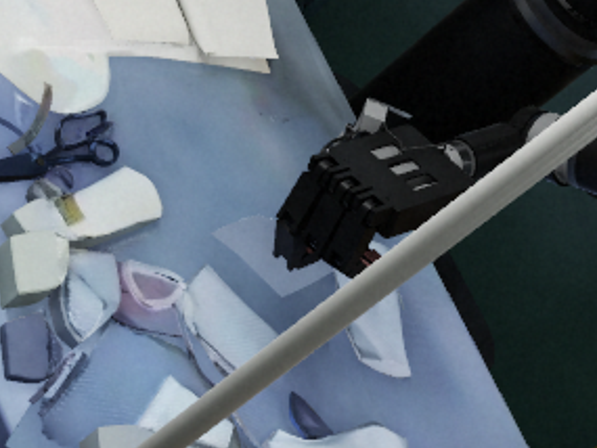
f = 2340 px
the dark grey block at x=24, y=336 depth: 7.6 ft
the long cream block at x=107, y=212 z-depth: 8.1 ft
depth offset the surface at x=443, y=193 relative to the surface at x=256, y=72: -1.4 ft
